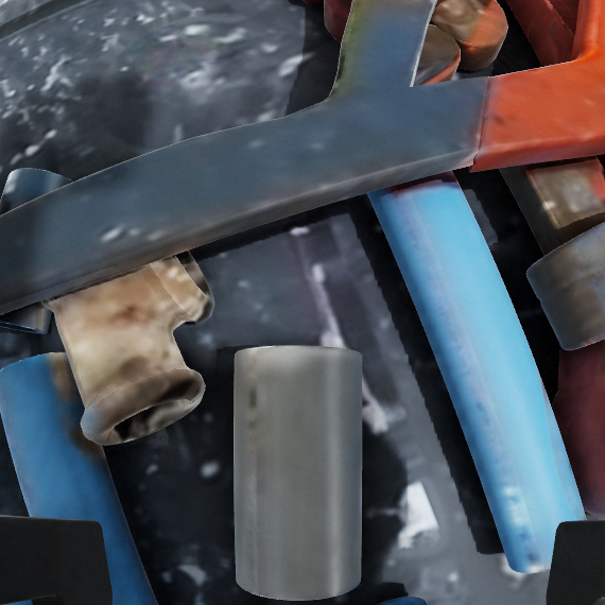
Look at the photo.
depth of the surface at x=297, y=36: 14.0 centimetres.
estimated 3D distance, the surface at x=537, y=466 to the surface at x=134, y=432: 8.7 centimetres.
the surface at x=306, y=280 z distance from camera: 12.3 centimetres.
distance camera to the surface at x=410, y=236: 10.6 centimetres.
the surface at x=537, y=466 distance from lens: 9.0 centimetres.
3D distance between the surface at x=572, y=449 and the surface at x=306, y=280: 7.3 centimetres.
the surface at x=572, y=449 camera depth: 9.8 centimetres.
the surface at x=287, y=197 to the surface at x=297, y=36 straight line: 7.9 centimetres.
